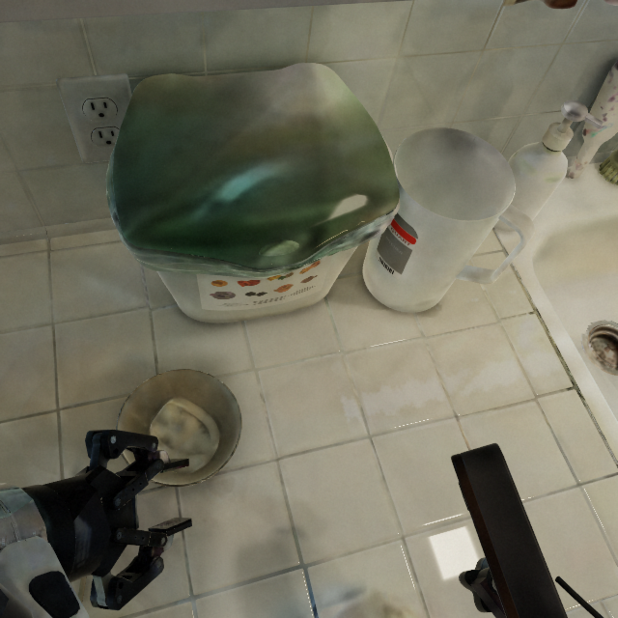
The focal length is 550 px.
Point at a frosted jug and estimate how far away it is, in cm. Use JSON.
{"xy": [465, 202], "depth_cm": 68.5}
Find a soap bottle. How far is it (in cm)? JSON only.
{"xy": [532, 181], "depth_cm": 73.4}
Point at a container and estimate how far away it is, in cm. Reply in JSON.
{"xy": [174, 266], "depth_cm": 53.3}
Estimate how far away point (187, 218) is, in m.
0.516
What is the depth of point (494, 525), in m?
0.339
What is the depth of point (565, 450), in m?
0.665
